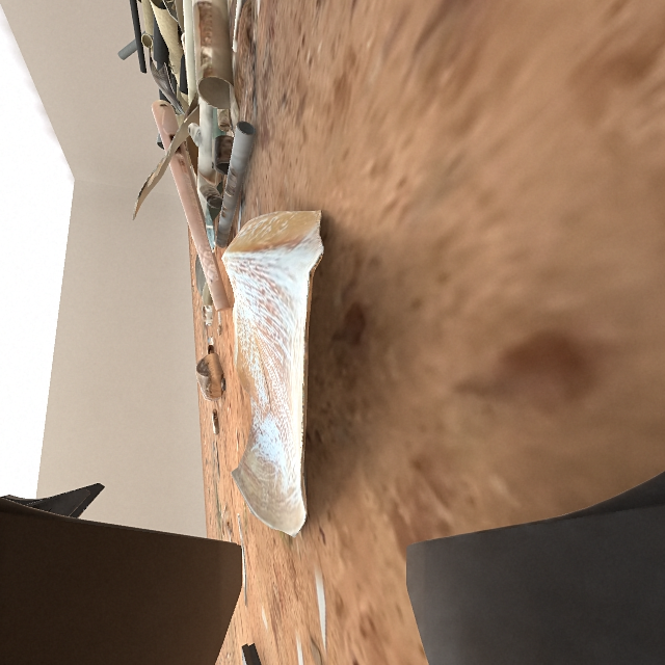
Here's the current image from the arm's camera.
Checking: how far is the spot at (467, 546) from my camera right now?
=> Approximately 42 mm.
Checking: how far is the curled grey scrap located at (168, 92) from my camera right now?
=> Approximately 639 mm.
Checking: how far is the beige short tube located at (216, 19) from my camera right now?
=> Approximately 357 mm.
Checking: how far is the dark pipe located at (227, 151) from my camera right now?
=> Approximately 362 mm.
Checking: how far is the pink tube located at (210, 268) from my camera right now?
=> Approximately 537 mm.
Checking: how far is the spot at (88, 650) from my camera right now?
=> Approximately 29 mm.
